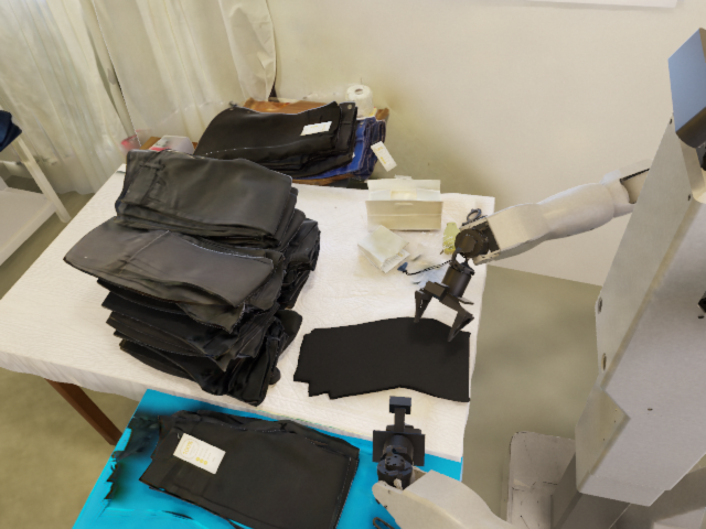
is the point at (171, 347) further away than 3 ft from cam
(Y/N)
Y.

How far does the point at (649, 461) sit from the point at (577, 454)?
0.8 ft.

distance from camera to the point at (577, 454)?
4.1 ft.

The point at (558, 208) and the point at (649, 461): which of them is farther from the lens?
The point at (558, 208).

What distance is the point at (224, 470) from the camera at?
4.0 ft.

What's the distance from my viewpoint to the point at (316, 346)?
4.6 ft.

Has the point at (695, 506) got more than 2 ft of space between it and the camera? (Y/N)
Y.

